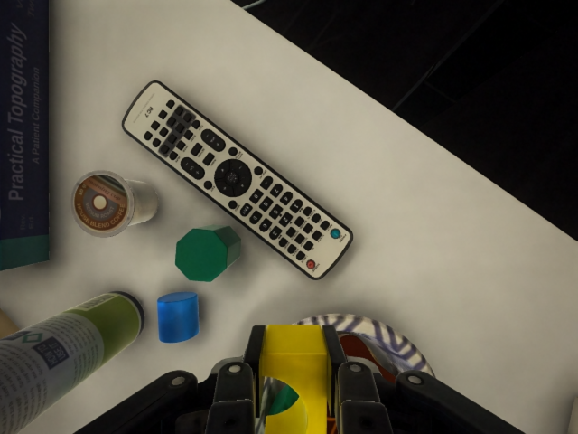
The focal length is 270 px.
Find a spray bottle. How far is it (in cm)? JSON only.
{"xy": [73, 338], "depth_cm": 17.5}
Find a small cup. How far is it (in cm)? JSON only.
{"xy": [97, 196], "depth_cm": 19.4}
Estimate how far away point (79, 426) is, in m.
0.253
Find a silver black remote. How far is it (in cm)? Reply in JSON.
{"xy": [227, 162], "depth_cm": 21.3}
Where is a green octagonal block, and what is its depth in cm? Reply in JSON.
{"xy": [217, 246], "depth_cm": 19.7}
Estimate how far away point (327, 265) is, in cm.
21.4
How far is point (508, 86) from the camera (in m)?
0.931
